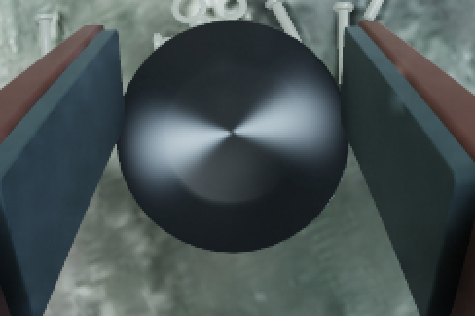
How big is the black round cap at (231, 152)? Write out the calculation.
Real span ≈ 4.6 cm
Edges: (216, 251), (252, 21)
Span in pixels = √((252 − 216)² + (251 − 21)²) = 233 px
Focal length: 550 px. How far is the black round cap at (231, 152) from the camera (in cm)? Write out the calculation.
Distance = focal length × real span ÷ span in pixels = 550 × 4.6 ÷ 233 = 10.9 cm
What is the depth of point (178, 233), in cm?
10.5
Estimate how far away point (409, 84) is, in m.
0.072
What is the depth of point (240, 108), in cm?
10.7
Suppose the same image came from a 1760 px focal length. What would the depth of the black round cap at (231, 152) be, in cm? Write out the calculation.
Distance = focal length × real span ÷ span in pixels = 1760 × 4.6 ÷ 233 = 34.7 cm
